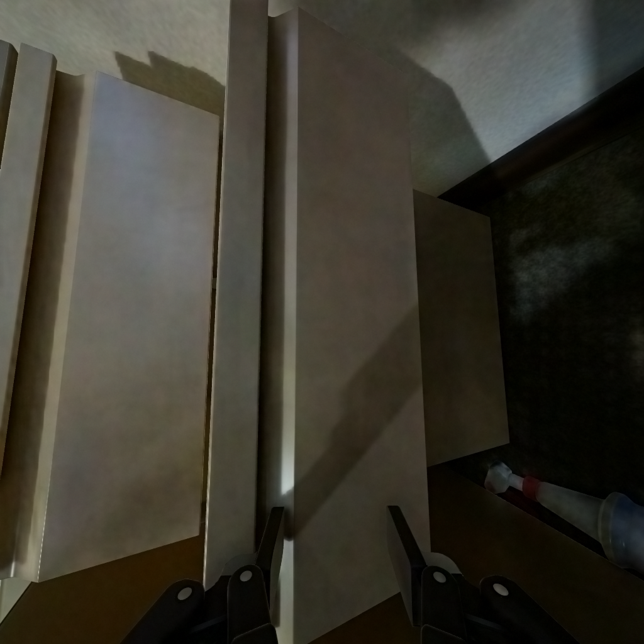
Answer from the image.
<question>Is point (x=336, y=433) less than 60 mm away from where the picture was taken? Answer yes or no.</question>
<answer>no</answer>
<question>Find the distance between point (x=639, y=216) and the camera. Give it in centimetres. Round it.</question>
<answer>32 cm</answer>
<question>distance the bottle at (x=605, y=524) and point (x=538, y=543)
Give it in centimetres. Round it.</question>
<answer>8 cm</answer>
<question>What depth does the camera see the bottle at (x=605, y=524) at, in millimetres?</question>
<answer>290 mm</answer>
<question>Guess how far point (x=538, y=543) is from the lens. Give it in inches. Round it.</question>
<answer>12 in</answer>
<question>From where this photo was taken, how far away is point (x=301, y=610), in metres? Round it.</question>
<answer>0.12 m</answer>
